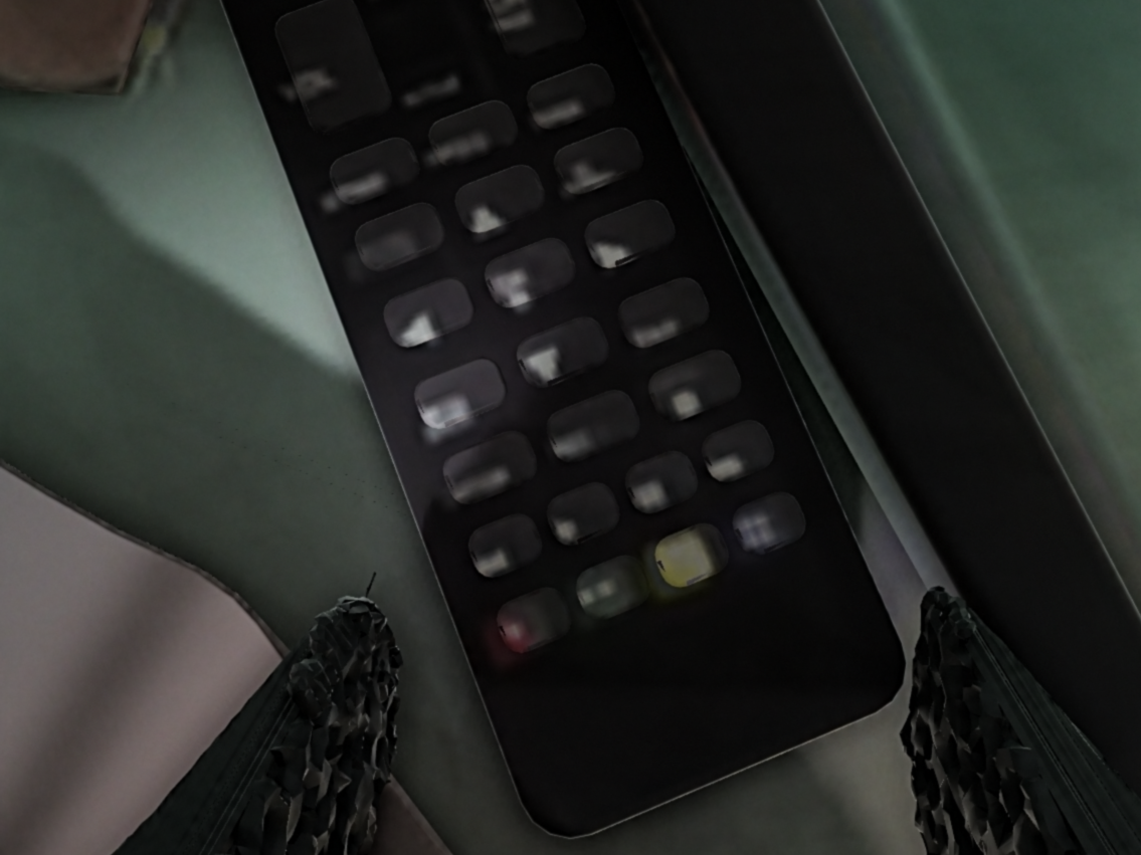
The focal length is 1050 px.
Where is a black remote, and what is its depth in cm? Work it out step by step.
Position in the image: (702, 567)
Edge pixels: (375, 413), (739, 277)
Span in the image = sqrt((739 - 375)^2 + (413 - 277)^2) = 389 px
True span ≈ 4.5 cm
Depth = focal length * true span / span in the image = 1050 * 4.5 / 389 = 12.1 cm
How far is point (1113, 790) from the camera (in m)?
0.078
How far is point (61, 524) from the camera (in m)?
0.110
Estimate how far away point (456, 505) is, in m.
0.120
